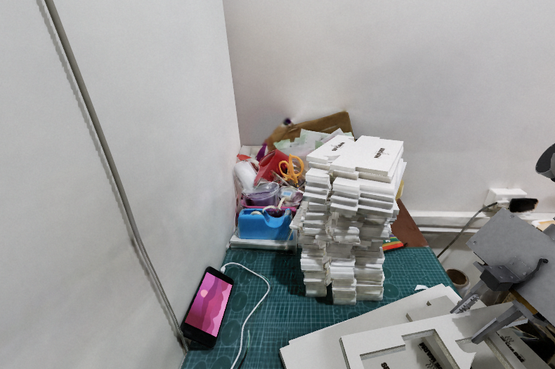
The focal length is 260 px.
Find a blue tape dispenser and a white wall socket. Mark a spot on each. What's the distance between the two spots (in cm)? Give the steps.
Blue tape dispenser: pixel (270, 225), depth ≈ 73.4 cm
White wall socket: pixel (514, 205), depth ≈ 97.8 cm
Gap in the image plane ≈ 88.9 cm
Depth gap = 97.8 − 73.4 = 24.4 cm
Total distance = √(gap in the image plane² + depth gap²) = √(88.9² + 24.4²) = 92.2 cm
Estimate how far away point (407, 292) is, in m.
0.625
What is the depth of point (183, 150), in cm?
49.9
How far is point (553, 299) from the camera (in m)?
0.283
